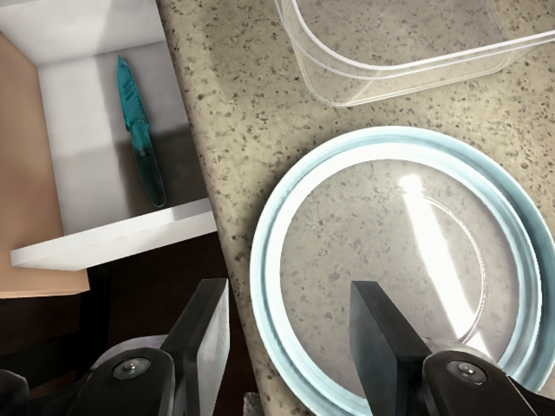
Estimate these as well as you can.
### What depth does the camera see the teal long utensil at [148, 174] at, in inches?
approximately 13.0 inches

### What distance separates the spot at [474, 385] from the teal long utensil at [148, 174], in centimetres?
approximately 33.4 centimetres

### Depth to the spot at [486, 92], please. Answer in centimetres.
approximately 23.9 centimetres

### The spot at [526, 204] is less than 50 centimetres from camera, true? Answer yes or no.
yes

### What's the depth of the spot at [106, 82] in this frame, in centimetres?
approximately 36.8 centimetres

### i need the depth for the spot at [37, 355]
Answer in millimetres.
approximately 655 millimetres

